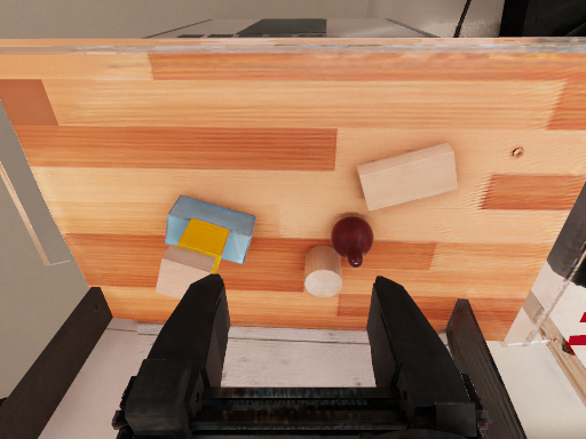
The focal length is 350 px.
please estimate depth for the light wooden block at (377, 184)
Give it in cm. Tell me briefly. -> 23.4 cm or so.
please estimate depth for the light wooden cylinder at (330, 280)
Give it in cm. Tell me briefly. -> 26.4 cm or so.
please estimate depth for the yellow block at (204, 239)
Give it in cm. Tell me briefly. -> 22.7 cm or so.
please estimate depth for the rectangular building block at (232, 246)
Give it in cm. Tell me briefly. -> 25.3 cm or so.
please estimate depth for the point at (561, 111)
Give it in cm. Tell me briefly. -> 21.7 cm or so.
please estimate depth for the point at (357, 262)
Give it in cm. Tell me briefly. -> 23.6 cm or so.
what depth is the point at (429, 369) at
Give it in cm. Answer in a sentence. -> It's about 9.4 cm away.
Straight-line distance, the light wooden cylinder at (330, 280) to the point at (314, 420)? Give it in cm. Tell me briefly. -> Straight line: 17.4 cm.
